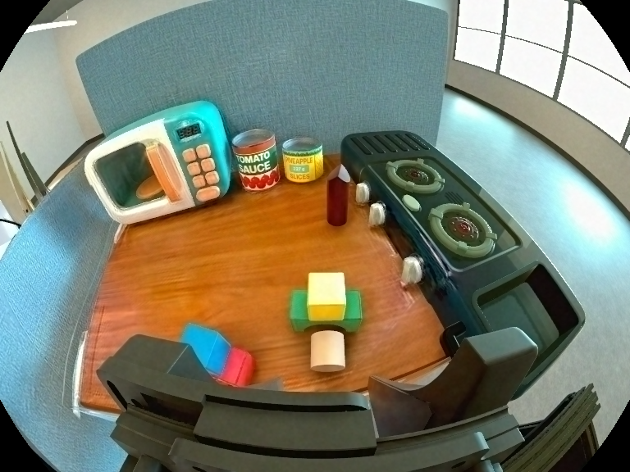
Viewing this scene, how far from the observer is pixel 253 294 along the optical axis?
9.87 inches

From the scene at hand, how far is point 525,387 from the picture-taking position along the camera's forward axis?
0.12 meters

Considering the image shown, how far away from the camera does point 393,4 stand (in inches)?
10.44

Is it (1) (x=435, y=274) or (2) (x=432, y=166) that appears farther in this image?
(2) (x=432, y=166)

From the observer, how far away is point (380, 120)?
1.420ft

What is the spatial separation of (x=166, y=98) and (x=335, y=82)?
0.947ft

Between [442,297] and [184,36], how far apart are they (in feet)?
1.58

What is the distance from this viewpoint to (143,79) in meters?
0.27

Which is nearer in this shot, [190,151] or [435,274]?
[435,274]

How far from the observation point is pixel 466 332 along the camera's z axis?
17.6 cm

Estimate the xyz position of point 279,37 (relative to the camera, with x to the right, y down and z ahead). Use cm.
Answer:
(-5.5, -30.7, 28.7)

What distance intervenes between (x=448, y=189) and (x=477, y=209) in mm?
51

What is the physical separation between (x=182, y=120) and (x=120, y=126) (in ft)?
0.61

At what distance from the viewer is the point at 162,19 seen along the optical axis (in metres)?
0.21

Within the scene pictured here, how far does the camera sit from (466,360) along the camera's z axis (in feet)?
0.14

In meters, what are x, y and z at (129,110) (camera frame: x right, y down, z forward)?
(-0.316, -0.214, 0.292)

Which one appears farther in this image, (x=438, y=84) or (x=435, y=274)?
(x=438, y=84)
